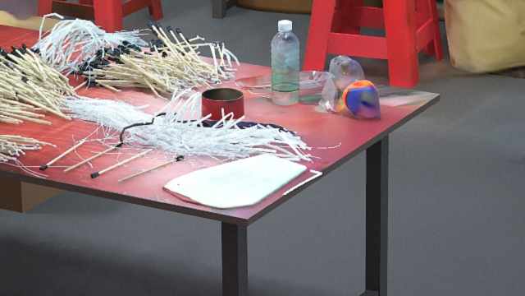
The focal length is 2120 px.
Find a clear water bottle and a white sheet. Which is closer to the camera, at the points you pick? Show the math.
Clear water bottle: at (289, 85), depth ≈ 495.9 cm
White sheet: at (250, 182), depth ≈ 448.1 cm
Comparison: 448.1 < 495.9
Closer: white sheet
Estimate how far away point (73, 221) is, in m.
6.07
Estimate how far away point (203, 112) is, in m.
4.91
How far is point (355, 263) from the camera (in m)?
5.76
